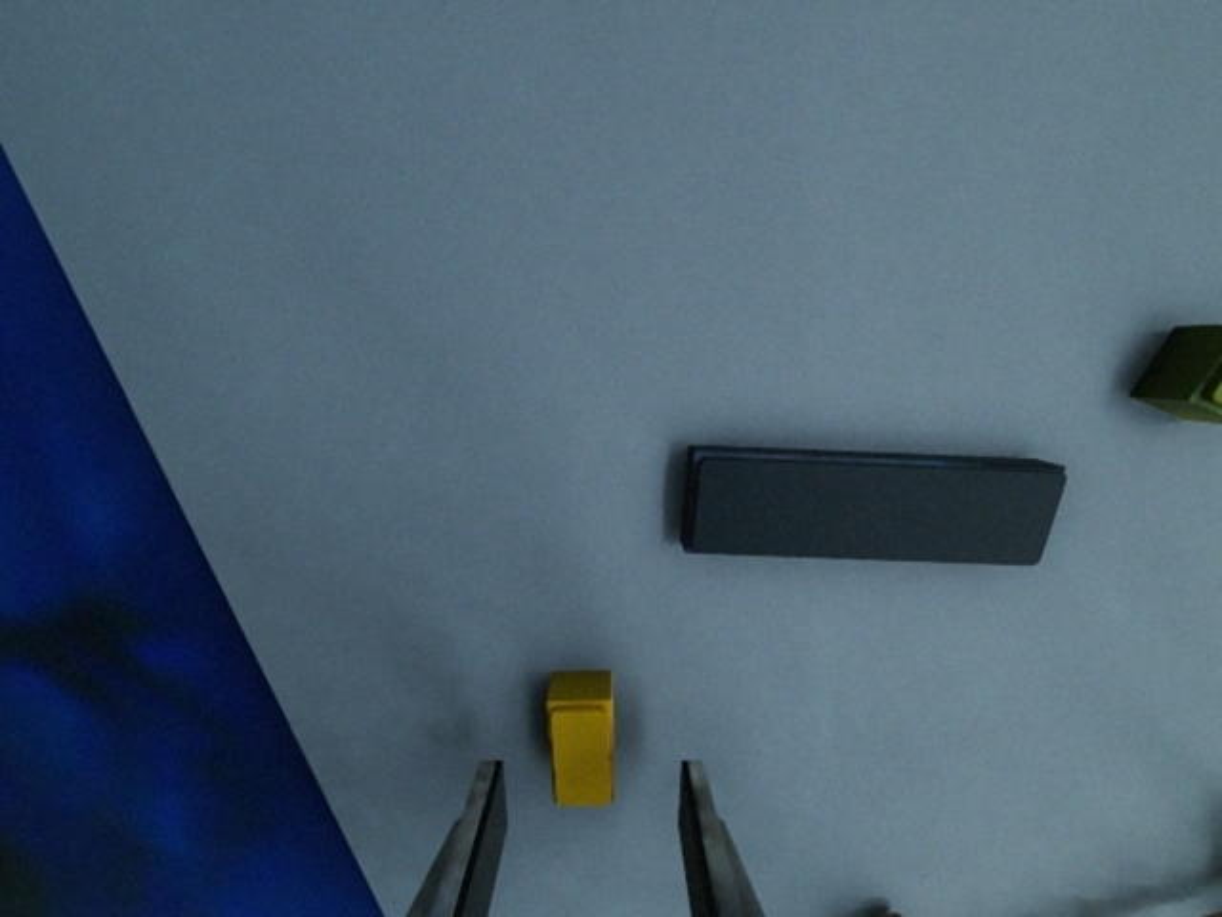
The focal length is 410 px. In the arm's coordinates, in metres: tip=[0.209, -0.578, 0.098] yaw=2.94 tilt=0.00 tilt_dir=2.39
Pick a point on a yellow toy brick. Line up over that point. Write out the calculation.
Yellow toy brick: pixel (569, 696)
Going straight down, the gripper lands at: (593, 768)
Offset right in the image ~ -0.006 m
Offset up in the image ~ 0.018 m
Image right, in the arm's axes = (cos(yaw), sin(yaw)) = (cos(2.94), sin(2.94)) = (-0.980, 0.200)
Image up, in the arm's axes = (-sin(yaw), cos(yaw)) = (-0.200, -0.980)
Move = offset right * image right + offset up * image up = -0.006 * (-0.980, 0.200) + 0.018 * (-0.200, -0.980) = (0.002, -0.019) m
New position = tip + move = (0.209, -0.578) + (0.002, -0.019) = (0.211, -0.597) m
Length of the move = sqrt(0.002**2 + (-0.019)**2) = 0.019 m
Lined up before moving (within 0.02 m)? 0.019 < 0.02, so yes
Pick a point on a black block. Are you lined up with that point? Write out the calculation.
Black block: pixel (743, 509)
Going straight down, the gripper lands at: (593, 768)
Offset right in the image ~ 0.032 m
Offset up in the image ~ 0.066 m
Image right, in the arm's axes = (cos(yaw), sin(yaw)) = (cos(2.94), sin(2.94)) = (-0.980, 0.200)
Image up, in the arm's axes = (-sin(yaw), cos(yaw)) = (-0.200, -0.980)
Move = offset right * image right + offset up * image up = 0.032 * (-0.980, 0.200) + 0.066 * (-0.200, -0.980) = (-0.045, -0.058) m
New position = tip + move = (0.209, -0.578) + (-0.045, -0.058) = (0.164, -0.636) m
Length of the move = sqrt((-0.045)**2 + (-0.058)**2) = 0.073 m
Lined up (within 0.02 m)? 0.073 >= 0.02, so no
